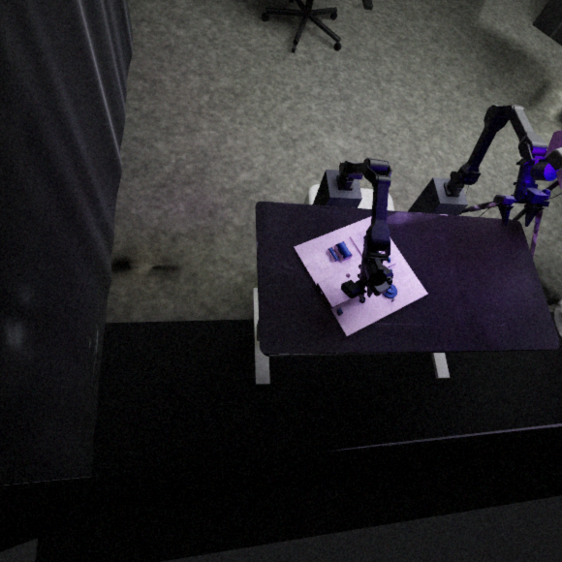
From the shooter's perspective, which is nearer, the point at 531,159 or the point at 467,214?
the point at 531,159

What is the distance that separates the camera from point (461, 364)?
2.221m

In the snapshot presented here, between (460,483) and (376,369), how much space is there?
2.306 feet

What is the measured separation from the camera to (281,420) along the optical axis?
6.380 feet

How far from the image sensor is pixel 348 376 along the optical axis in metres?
2.090

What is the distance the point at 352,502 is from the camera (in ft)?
6.010

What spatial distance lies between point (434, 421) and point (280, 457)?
33.14 inches

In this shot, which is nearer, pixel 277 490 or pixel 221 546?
pixel 221 546

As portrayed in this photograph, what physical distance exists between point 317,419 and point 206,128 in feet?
6.249

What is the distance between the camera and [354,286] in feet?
4.343

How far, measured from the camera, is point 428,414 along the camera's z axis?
2.067 meters

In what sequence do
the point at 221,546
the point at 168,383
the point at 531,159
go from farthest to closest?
1. the point at 168,383
2. the point at 221,546
3. the point at 531,159

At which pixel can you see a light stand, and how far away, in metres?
[559, 154], 0.961 metres

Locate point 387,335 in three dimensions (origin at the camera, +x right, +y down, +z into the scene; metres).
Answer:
(0.379, 0.195, 1.410)

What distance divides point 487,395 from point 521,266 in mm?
886

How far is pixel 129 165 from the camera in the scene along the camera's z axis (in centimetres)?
244.5

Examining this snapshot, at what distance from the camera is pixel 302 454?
188.9cm

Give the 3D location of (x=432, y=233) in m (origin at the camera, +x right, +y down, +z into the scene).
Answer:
(0.630, -0.199, 1.645)
